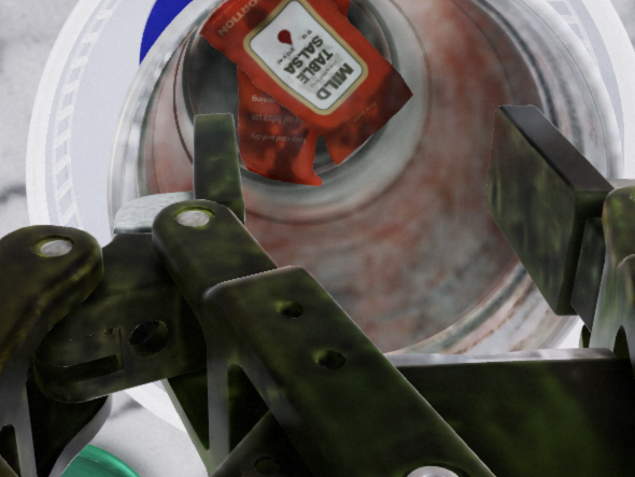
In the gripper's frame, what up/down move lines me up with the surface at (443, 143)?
3.0cm down.
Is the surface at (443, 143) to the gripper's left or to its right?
Right.
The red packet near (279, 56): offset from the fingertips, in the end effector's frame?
0.4cm to the left, then 1.4cm down, then 9.7cm forward.
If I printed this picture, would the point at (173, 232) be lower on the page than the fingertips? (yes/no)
Yes.
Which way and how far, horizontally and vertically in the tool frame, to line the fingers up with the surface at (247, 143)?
1.3cm to the left, then 4.4cm down.
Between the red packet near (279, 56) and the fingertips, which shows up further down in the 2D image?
The fingertips.
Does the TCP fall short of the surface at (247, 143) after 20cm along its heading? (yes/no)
No.
